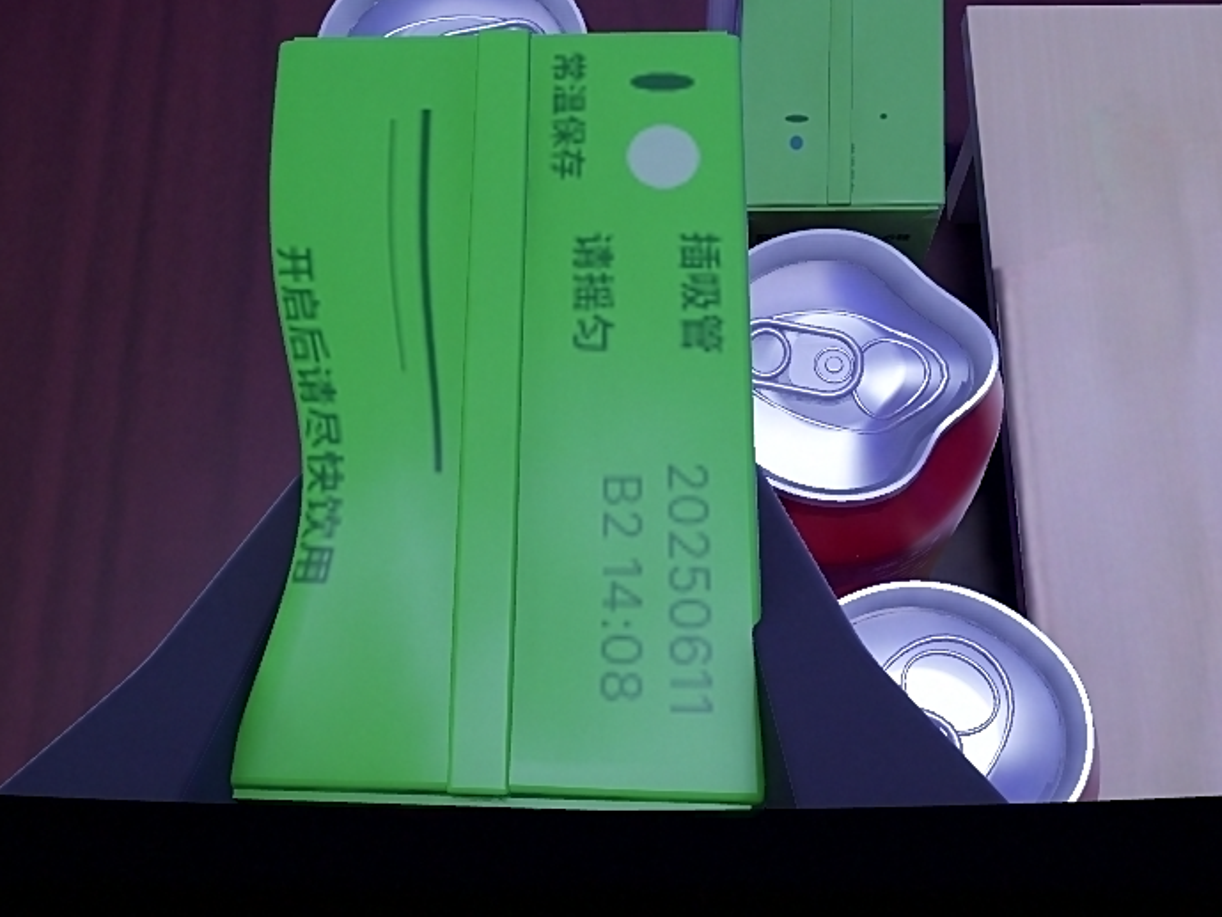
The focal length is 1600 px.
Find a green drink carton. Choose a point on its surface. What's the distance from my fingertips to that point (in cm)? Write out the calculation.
Where the fingertips would meet: at (527, 511), depth ≈ 14.7 cm
Green drink carton: at (603, 245), depth ≈ 12.5 cm
Ahead = object depth - fingertip depth = 12.5 - 14.7 = -2.2 cm
Right of the fingertips ≈ 0.7 cm
Down from the fingertips ≈ -2.2 cm
Straight-line distance = √(ahead² + right² + down²) = √((-2.2)² + 0.7² + (-2.2)²) = 3.2 cm
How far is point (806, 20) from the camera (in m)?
0.326
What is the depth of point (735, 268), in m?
0.124
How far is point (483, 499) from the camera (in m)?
0.117
